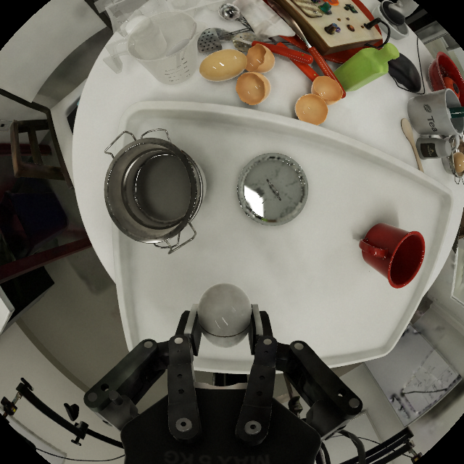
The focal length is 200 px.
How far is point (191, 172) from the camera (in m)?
0.16
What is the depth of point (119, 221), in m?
0.18
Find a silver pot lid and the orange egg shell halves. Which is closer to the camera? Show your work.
Silver pot lid: pixel (280, 191), depth ≈ 26.5 cm
Orange egg shell halves: pixel (307, 110), depth ≈ 23.9 cm
Depths: 23.9 < 26.5
Closer: orange egg shell halves
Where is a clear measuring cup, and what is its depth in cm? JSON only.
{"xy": [168, 27], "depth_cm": 15.2}
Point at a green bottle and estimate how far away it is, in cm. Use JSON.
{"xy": [362, 70], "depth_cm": 16.4}
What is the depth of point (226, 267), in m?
0.30
